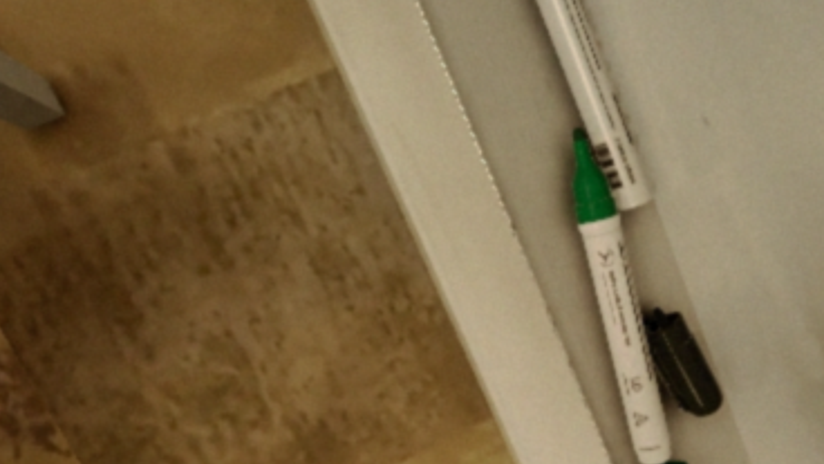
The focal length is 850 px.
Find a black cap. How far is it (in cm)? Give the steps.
Pixel: (688, 370)
Opposite edges: (653, 309), (707, 416)
Size in pixels = √((707 − 653)² + (416 − 309)²) = 120 px
Physical size ≈ 4.7 cm
Depth = focal length × physical size / size in pixels = 850 × 4.7 / 120 = 33.3 cm
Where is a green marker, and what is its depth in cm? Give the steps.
Pixel: (590, 191)
Opposite edges: (576, 127), (659, 463)
Size in pixels = √((659 − 576)² + (463 − 127)²) = 346 px
Physical size ≈ 13.0 cm
Depth = focal length × physical size / size in pixels = 850 × 13.0 / 346 = 31.9 cm
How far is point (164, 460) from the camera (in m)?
1.070
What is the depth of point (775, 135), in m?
0.229
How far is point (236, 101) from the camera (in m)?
1.037
